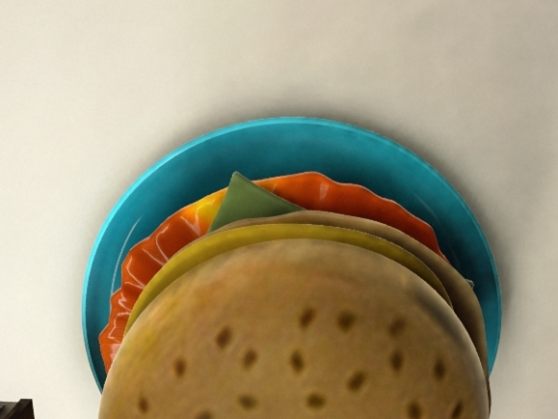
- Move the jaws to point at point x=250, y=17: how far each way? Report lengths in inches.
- 0.4 in to the left, 2.9 in up
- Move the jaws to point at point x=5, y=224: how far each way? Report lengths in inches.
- 2.7 in to the left, 1.1 in up
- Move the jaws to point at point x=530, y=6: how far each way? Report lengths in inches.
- 2.1 in to the right, 3.0 in up
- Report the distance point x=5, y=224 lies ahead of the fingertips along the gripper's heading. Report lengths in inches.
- 1.6 in
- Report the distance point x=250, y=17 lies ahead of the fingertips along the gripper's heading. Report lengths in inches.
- 1.6 in
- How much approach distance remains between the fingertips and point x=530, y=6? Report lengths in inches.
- 1.6 in
